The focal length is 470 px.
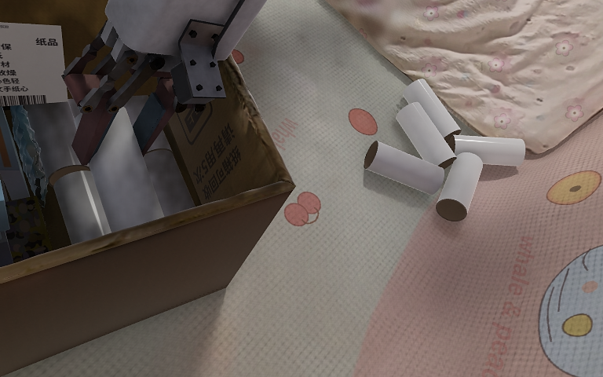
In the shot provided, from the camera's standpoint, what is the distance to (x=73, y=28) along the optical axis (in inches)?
15.87

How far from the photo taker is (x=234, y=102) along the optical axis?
37.2 cm

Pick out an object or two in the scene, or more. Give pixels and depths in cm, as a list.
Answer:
- white paper tube (465, 181): 63.3 cm

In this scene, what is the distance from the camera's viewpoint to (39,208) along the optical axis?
1.365 feet

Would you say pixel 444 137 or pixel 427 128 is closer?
pixel 427 128

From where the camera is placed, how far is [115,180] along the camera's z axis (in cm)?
35.4

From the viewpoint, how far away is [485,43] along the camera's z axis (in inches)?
29.74

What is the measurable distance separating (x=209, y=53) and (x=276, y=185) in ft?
0.322

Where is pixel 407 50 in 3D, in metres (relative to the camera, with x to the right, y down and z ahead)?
(0.174, -0.226, 0.775)

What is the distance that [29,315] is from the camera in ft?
0.970

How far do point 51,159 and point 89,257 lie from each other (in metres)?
0.215

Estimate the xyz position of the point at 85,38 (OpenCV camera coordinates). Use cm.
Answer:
(-18.9, -13.2, 41.4)

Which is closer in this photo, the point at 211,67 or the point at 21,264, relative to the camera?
the point at 21,264

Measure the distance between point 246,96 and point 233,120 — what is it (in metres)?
0.025

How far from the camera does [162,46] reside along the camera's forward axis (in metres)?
0.289

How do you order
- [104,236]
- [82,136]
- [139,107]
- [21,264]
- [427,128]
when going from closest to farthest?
1. [21,264]
2. [104,236]
3. [82,136]
4. [139,107]
5. [427,128]

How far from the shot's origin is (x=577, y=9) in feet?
2.390

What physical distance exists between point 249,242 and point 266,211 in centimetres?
5.3
